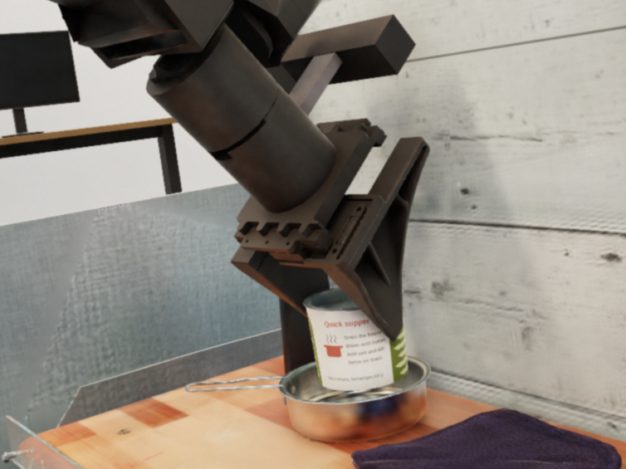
Operator: The silver metal pot @ column 334, row 407: how much farther than the spot at column 552, row 468 (cm)?
Robot: 8.8 cm
Operator: Where along the depth axis is the purple cloth @ column 435, row 467, counting from the camera (cm)?
Robot: 46.6 cm
Operator: What's the range from the camera to the spot at column 514, row 416 (cm)?
Robot: 52.5 cm
Operator: Depth reading at the spot at column 235, row 122 (cm)?
Robot: 48.2 cm
Operator: Give me the range from the camera to the spot at column 360, row 62. I need it in cm.
Robot: 53.9 cm
Operator: Say the depth of the spot at column 329, row 163. I need it in cm.
Robot: 52.0 cm
Operator: What's the depth of the spot at column 251, row 156 in this frame (cm)?
Robot: 49.6 cm
